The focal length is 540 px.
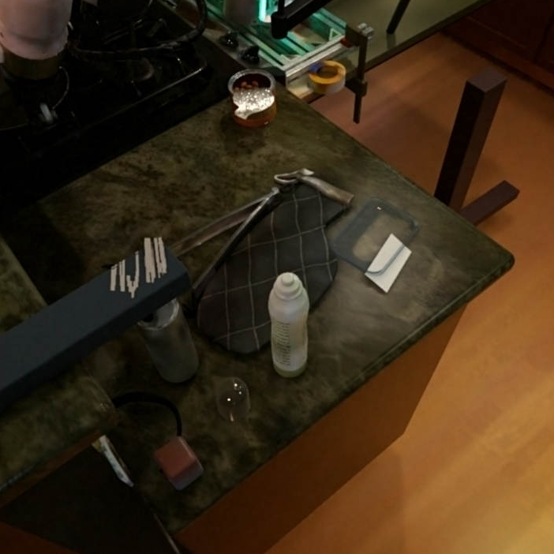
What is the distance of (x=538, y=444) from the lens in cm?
158.6

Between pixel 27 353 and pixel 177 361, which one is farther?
pixel 177 361

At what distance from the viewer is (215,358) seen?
0.765 metres

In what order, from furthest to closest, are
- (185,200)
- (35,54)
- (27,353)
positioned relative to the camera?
(185,200), (35,54), (27,353)

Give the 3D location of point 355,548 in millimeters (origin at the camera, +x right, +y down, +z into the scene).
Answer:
(210, 726, 1444)

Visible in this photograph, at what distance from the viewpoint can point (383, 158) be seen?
7.429 feet

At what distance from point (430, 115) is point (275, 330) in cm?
201.6

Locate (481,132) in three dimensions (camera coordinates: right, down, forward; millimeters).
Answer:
(529, -371, 1441)

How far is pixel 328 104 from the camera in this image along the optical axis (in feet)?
8.095

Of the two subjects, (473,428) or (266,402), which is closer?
(266,402)

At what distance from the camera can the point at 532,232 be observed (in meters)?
2.022

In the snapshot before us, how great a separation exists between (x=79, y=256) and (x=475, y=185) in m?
1.718

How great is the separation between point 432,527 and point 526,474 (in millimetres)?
314

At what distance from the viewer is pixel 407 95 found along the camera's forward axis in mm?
2478

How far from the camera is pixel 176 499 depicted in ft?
2.158

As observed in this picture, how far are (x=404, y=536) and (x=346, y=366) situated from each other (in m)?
0.943

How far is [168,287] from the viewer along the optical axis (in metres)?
0.588

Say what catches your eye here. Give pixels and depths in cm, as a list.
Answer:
- oven cloth (224,301): 80.5 cm
- reddish charger (174,453): 62.9 cm
